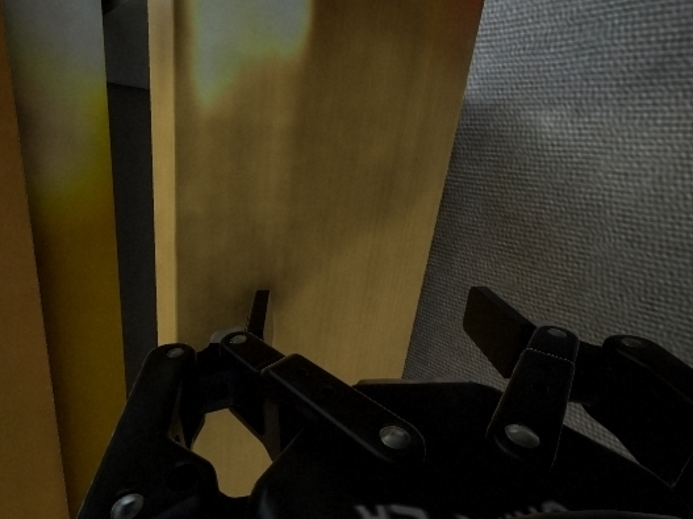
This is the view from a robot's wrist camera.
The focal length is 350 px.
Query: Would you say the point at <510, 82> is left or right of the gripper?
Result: Right.
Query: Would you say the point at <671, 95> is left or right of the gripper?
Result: Right.
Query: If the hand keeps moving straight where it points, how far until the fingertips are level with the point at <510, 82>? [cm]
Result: Approx. 35.1 centimeters.
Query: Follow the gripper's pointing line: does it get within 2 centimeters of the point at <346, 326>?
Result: No.
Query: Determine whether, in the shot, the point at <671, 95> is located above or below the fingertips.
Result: Above.
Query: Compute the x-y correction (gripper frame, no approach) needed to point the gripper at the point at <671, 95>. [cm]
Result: 33.9 centimeters to the right and 10.1 centimeters up.
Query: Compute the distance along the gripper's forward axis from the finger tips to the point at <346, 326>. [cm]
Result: Approx. 3.3 centimeters.
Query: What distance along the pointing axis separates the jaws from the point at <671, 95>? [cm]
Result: Approx. 23.8 centimeters.
